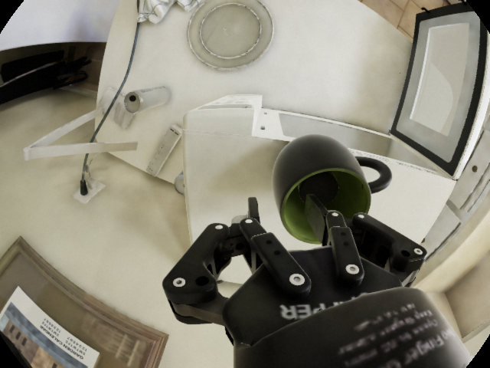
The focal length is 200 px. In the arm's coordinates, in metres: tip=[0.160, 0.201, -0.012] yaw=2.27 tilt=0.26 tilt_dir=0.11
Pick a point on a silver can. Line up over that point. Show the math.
Silver can: pixel (151, 97)
Spot straight below the gripper: (280, 204)
Gap right in the image: about -0.306 m
Gap up in the image: about 0.084 m
Image right, in the arm's axes = (cos(yaw), sin(yaw)) = (cos(2.27), sin(2.27)) = (-0.644, 0.765)
Image up, in the arm's axes = (-sin(yaw), cos(yaw)) = (-0.765, -0.644)
Move = gap right * image right + gap up * image up = -0.306 * (-0.644, 0.765) + 0.084 * (-0.765, -0.644) = (0.133, -0.288) m
Target = tip + move = (0.160, 0.201) + (0.133, -0.288) = (0.293, -0.087) m
Length of the move = sqrt(0.133^2 + (-0.288)^2) = 0.317 m
Lined up before the move (within 0.02 m)? 0.317 >= 0.02, so no
